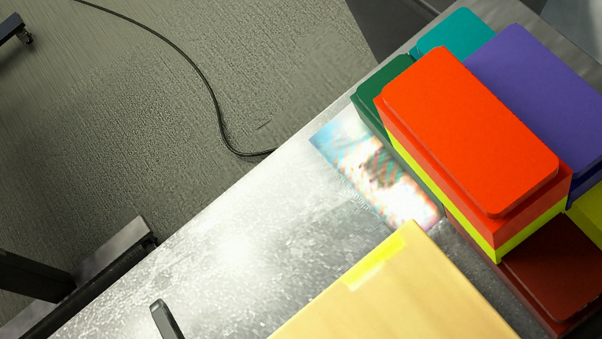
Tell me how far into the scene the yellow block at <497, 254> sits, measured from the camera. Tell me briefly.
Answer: Estimated at 0.68 m.
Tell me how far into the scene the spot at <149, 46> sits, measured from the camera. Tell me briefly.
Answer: Estimated at 2.22 m.
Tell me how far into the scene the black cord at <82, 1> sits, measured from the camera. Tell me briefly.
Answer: Estimated at 2.38 m.
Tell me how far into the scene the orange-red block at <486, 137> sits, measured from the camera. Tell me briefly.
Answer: Estimated at 0.62 m.
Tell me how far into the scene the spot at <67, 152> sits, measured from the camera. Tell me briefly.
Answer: Estimated at 2.16 m.
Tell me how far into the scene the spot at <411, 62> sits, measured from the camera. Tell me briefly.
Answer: Estimated at 0.82 m.
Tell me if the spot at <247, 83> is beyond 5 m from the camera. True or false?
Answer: False
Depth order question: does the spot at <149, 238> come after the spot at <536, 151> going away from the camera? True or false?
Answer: True
